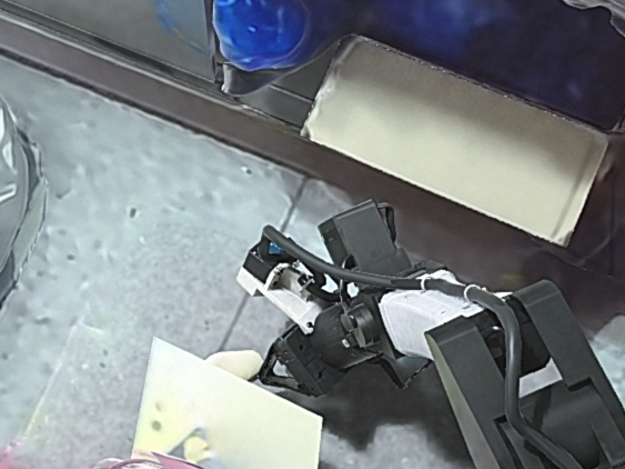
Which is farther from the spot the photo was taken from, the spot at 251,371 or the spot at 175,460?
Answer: spot at 251,371
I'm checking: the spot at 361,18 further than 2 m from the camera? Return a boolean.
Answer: False
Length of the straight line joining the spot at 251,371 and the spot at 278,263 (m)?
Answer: 0.16
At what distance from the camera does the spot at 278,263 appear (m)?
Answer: 1.27
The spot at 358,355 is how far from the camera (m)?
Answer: 1.24
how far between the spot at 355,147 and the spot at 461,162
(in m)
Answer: 0.09
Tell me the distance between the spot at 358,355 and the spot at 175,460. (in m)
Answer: 0.21
